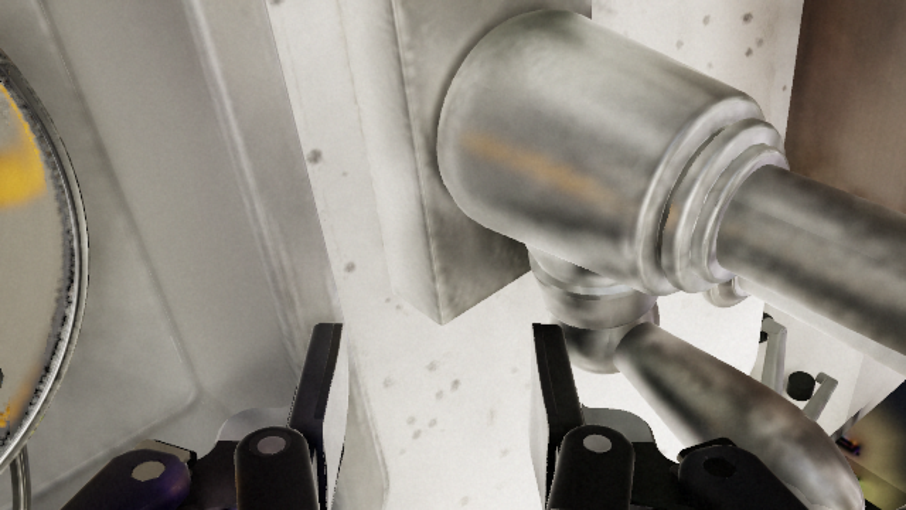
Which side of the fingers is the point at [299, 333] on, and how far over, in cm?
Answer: Left by 3.1 cm
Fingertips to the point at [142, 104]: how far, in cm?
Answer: 8.3 cm
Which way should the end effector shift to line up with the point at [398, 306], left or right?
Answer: Left
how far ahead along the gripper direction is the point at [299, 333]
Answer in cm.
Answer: 0.5 cm
